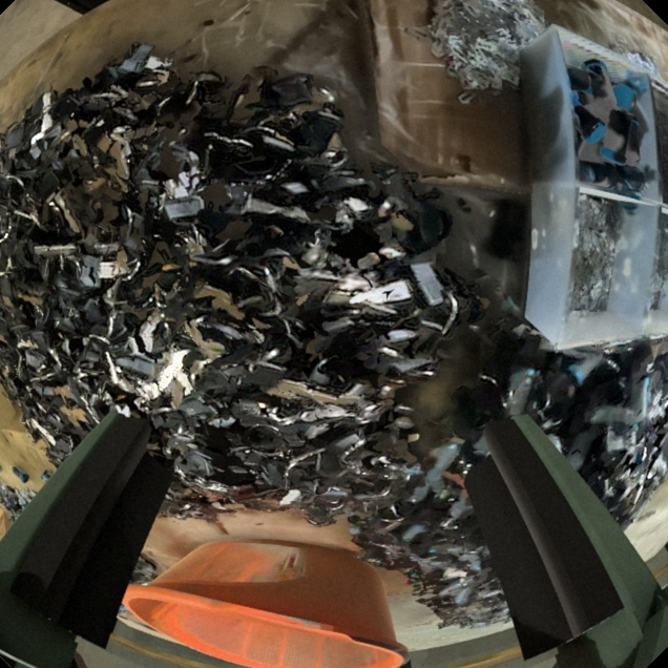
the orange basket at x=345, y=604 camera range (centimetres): 20.6
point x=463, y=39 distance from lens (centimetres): 10.7
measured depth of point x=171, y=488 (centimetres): 18.3
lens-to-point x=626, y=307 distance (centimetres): 15.1
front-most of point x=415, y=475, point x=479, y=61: point x=479, y=61
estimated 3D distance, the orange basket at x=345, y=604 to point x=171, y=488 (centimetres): 18.0
